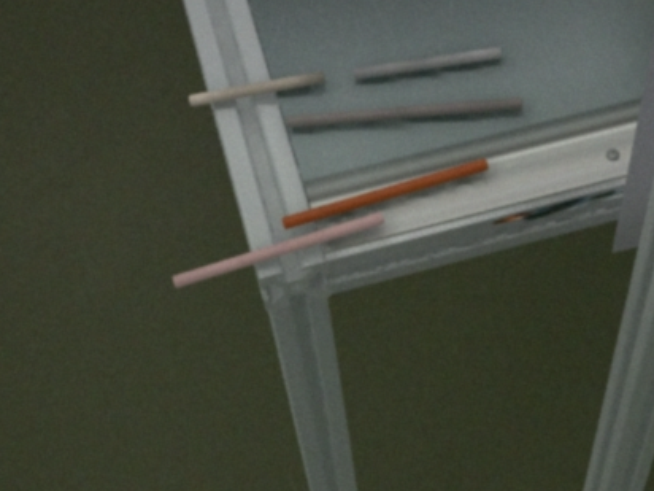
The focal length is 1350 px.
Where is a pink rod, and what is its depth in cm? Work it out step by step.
Location: (208, 272)
Edge pixels: (173, 282), (382, 217)
Apparent size = sqrt((382 - 173)**2 + (282 - 217)**2) = 219 px
True size ~ 13.9 cm
Depth = focal length * true size / apparent size = 1350 * 13.9 / 219 = 85.7 cm
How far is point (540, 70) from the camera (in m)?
0.95
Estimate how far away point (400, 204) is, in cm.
88.8
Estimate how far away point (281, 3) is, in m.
0.98
